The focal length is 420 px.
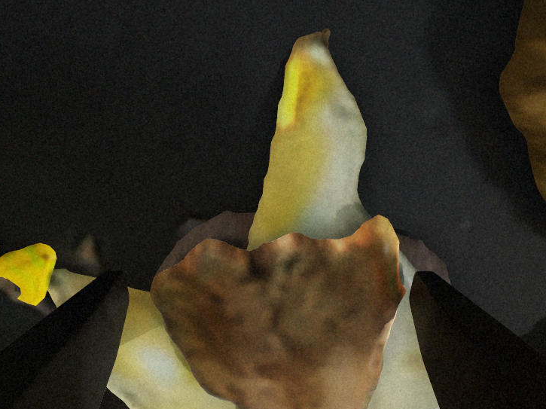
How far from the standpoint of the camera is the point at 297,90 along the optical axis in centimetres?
10.8

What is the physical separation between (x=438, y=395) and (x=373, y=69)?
81mm

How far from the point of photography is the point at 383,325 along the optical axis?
0.110 meters

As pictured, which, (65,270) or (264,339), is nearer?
(264,339)

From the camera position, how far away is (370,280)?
0.344ft

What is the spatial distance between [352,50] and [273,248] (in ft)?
0.182

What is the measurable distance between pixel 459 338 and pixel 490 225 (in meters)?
0.055

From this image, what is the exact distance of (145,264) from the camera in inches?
5.14

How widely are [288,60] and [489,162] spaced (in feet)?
0.209

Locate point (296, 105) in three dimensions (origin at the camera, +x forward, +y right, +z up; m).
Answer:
(0.109, 0.006, 0.026)

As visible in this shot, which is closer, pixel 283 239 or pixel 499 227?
pixel 283 239

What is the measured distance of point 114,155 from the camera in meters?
0.119

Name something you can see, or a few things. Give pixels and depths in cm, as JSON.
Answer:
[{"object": "pink brown bacon strip", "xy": [285, 331], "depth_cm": 10.9}]

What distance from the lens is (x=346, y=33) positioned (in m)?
0.108

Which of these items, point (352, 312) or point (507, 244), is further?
point (507, 244)

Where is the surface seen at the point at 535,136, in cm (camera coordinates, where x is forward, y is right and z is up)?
(10.5, 6.5, 1.7)

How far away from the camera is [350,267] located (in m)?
0.104

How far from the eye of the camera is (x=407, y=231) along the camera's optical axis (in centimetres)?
12.7
